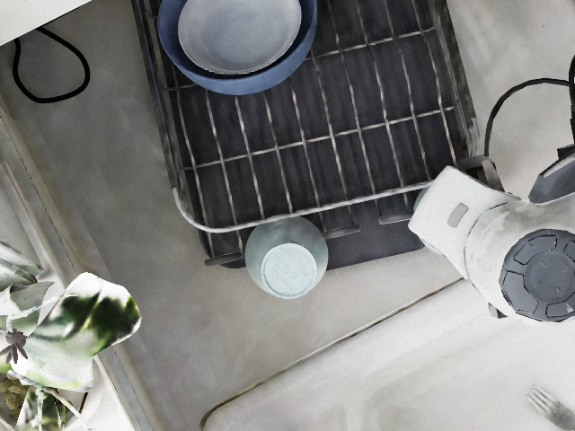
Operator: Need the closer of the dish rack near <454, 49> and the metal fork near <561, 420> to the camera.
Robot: the dish rack
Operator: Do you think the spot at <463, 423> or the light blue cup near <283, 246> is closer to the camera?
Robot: the light blue cup near <283, 246>
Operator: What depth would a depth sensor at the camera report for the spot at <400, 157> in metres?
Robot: 1.38 meters
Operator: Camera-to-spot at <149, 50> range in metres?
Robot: 1.37 meters
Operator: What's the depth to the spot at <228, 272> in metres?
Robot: 1.39 meters
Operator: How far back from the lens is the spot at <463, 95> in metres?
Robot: 1.33 meters
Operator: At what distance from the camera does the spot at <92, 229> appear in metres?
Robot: 1.40 meters
